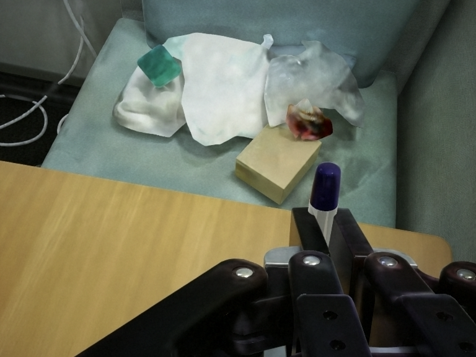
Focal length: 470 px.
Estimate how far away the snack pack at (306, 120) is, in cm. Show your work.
Actual size ≈ 6.1 cm
Edges: (289, 128), (323, 114)
Size in pixels = √((323 − 289)² + (128 − 114)²) = 37 px
Distance = focal length × actual size / size in pixels = 470 × 6.1 / 37 = 77.5 cm
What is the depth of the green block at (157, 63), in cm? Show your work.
Actual size ≈ 6.0 cm
Edges: (148, 52), (171, 80)
Size in pixels = √((171 − 148)² + (80 − 52)²) = 36 px
Distance = focal length × actual size / size in pixels = 470 × 6.0 / 36 = 78.3 cm
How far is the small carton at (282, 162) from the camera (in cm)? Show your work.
Actual size ≈ 10.4 cm
Edges: (253, 139), (301, 177)
Size in pixels = √((301 − 253)² + (177 − 139)²) = 61 px
Distance = focal length × actual size / size in pixels = 470 × 10.4 / 61 = 80.1 cm
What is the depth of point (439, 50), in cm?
86.8
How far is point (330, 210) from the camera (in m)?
0.157
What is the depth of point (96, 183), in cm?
45.0
